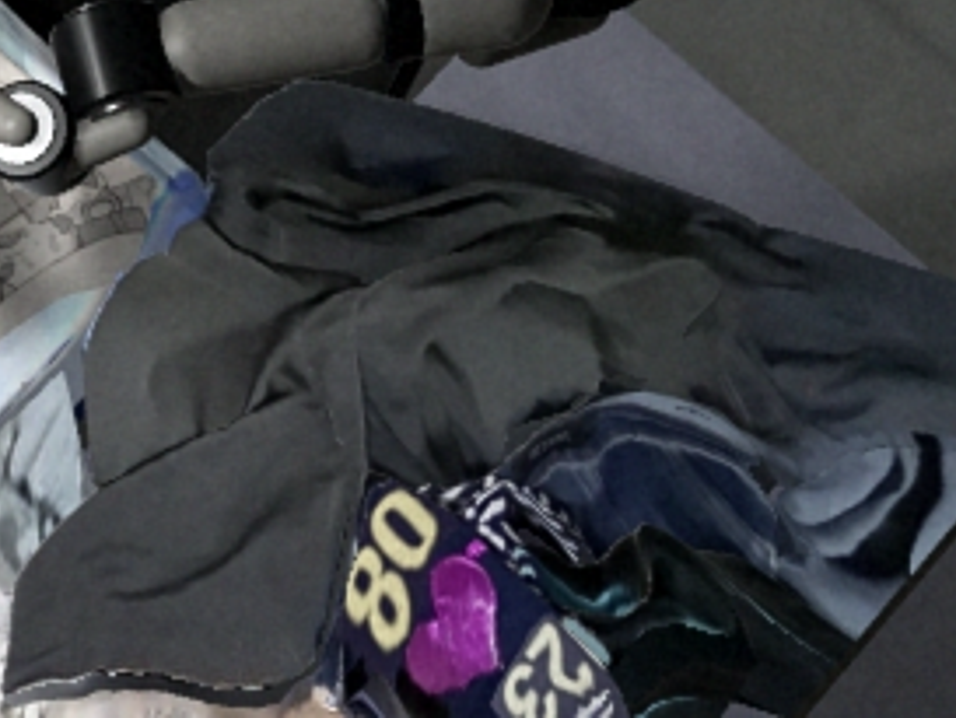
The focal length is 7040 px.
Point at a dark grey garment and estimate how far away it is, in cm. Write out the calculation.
Pixel: (271, 366)
Edge pixels: (10, 628), (561, 147)
Size in the image = √((561 - 10)² + (628 - 147)²) = 731 px
Physical size ≈ 47.1 cm
Distance = focal length · physical size / size in the image = 7040 · 47.1 / 731 = 453.6 cm
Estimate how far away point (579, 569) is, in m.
4.168
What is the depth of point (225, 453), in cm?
422.1
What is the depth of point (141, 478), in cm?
422.4
